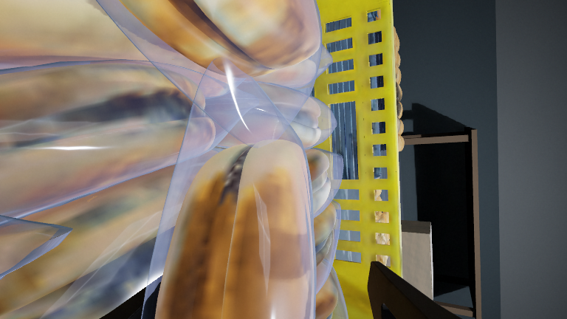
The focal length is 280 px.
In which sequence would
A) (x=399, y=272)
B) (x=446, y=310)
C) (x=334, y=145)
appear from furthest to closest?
1. (x=334, y=145)
2. (x=399, y=272)
3. (x=446, y=310)

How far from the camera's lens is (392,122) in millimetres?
305

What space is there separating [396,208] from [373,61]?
1.272 m

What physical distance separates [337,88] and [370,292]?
1.089 m

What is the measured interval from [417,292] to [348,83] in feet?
3.618

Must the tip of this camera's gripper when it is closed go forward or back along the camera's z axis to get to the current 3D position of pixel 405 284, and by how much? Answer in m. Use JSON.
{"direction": "back", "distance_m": 0.024}

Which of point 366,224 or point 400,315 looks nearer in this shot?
point 400,315

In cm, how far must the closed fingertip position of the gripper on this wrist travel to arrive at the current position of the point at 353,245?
24.1

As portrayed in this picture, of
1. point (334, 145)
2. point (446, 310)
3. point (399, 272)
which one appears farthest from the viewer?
point (334, 145)

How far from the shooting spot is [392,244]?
310 mm

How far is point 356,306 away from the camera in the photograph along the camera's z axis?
31.6 centimetres

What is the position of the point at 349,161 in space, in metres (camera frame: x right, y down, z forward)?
(0.268, 0.007, 1.135)

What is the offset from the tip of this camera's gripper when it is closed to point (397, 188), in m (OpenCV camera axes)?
(0.127, -0.014, 0.195)

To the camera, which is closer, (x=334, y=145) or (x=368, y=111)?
(x=368, y=111)

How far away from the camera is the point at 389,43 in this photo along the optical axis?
303 millimetres

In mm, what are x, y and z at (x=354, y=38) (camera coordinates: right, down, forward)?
(80, -139, 319)

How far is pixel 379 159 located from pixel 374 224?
7.3cm

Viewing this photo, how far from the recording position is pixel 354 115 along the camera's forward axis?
44.10 inches

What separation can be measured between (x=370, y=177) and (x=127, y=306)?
0.915 ft

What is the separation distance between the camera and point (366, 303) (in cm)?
31.5

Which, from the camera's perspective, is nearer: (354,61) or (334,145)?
(354,61)

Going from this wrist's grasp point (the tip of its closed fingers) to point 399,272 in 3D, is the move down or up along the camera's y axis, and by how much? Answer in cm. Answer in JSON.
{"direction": "down", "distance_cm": 7.8}

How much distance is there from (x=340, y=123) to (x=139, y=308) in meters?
1.115

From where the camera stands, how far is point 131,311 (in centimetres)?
7.5

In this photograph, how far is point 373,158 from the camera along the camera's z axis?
1.034 feet

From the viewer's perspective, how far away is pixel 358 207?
32.5 cm

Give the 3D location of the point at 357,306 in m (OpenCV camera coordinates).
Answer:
(0.084, 0.166, 0.315)
